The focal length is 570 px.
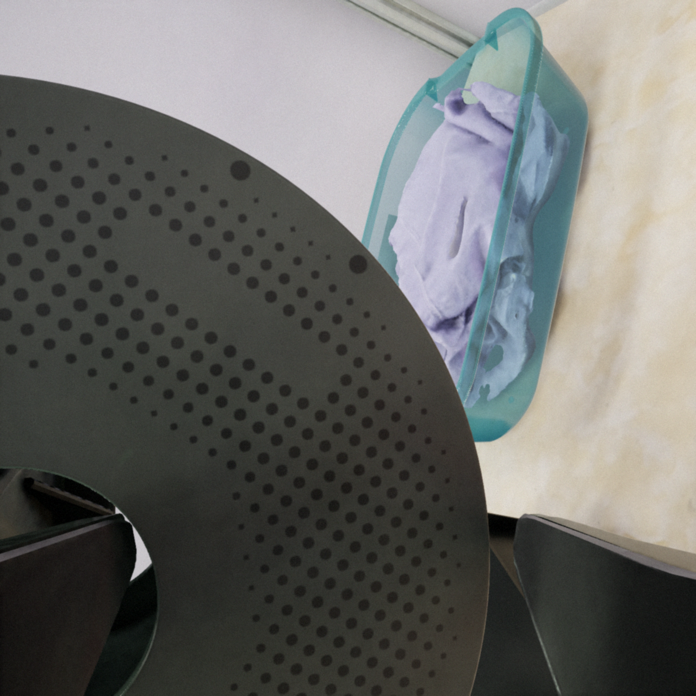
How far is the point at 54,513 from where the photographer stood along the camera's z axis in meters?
0.201

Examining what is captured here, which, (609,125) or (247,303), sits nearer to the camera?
(247,303)

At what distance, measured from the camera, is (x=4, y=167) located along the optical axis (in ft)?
0.345

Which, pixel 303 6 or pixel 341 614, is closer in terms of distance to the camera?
pixel 341 614

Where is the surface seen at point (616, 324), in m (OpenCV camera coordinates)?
(0.177, -0.016, 0.378)

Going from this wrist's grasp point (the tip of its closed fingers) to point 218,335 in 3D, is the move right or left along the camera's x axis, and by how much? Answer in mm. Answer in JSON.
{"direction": "left", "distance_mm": 22}

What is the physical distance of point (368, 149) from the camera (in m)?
0.751

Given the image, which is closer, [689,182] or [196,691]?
[196,691]

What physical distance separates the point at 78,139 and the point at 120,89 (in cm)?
63.8

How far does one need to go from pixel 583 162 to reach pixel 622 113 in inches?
1.67

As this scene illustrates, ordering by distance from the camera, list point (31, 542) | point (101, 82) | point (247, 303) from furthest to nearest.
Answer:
1. point (101, 82)
2. point (247, 303)
3. point (31, 542)

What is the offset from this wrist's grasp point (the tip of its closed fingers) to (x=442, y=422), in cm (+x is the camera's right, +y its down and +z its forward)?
(2.5, -1.6, 0.1)

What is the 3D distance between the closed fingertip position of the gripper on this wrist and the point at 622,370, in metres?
0.296

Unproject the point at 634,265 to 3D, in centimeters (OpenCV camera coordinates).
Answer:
(18.8, -5.5, 37.8)

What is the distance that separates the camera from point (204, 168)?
0.113 meters

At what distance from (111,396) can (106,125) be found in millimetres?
52

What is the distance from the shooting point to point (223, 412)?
0.380ft

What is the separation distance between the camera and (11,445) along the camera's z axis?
107 mm

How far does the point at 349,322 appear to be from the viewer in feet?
0.398

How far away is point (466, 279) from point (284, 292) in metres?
0.340

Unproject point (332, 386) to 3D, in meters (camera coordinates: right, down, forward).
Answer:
(-0.003, 0.008, 0.121)

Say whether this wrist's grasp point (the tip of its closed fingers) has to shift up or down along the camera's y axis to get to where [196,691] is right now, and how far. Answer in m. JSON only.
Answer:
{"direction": "down", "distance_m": 0.037}

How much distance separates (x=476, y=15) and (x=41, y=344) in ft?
2.372

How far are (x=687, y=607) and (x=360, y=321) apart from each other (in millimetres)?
75

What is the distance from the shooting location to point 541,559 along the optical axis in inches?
4.44

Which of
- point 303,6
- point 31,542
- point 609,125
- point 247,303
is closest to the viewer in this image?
point 31,542

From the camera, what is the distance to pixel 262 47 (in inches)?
27.10
